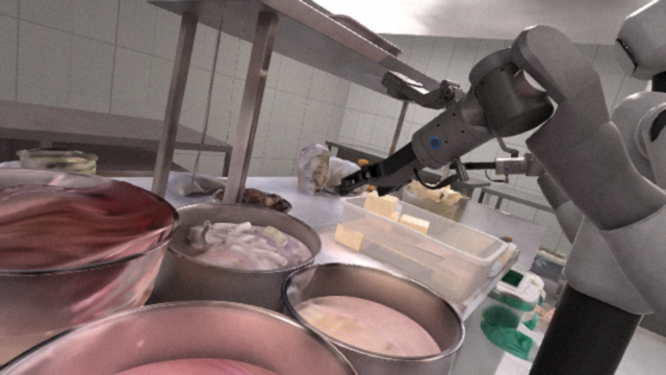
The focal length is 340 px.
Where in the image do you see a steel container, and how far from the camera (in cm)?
[30,153], 68.1 cm

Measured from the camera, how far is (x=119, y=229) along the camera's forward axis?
30.4 centimetres

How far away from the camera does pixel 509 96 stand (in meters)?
0.323

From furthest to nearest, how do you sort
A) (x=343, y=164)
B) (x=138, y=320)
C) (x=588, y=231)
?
(x=343, y=164) → (x=588, y=231) → (x=138, y=320)

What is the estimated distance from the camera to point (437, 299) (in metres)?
0.370

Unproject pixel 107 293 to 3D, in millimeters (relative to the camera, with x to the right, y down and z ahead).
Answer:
(-161, 76, 241)

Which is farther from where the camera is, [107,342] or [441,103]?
[441,103]

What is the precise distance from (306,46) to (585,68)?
1.697ft

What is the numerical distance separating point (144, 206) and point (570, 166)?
0.429 meters

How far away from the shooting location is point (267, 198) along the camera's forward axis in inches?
29.56

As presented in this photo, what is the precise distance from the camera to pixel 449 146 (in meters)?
0.388

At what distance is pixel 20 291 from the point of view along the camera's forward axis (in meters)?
0.201

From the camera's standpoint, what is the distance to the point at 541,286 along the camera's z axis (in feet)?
4.646

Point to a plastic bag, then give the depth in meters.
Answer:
(313, 180), 1.272 meters

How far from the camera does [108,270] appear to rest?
232mm

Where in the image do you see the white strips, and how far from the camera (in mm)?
(255, 243), 450 mm

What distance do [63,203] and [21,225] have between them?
4.4cm

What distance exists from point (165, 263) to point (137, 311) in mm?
114

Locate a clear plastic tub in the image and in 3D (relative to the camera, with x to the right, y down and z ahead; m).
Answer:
(438, 258), at (0.220, 0.149, 0.702)

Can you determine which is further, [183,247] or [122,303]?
[183,247]

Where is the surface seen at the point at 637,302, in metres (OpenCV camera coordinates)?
(0.542, 0.205, 0.600)
